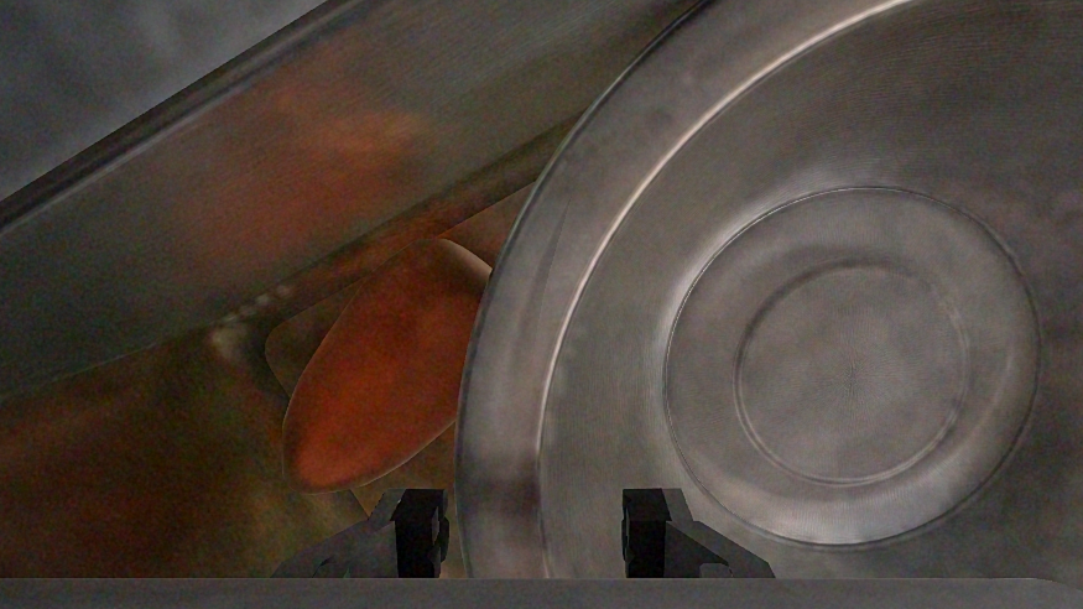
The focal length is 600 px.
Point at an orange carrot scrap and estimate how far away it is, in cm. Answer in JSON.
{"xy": [354, 389], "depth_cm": 20.7}
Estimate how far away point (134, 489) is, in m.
0.190
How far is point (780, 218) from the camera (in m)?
0.247
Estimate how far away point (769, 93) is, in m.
0.160
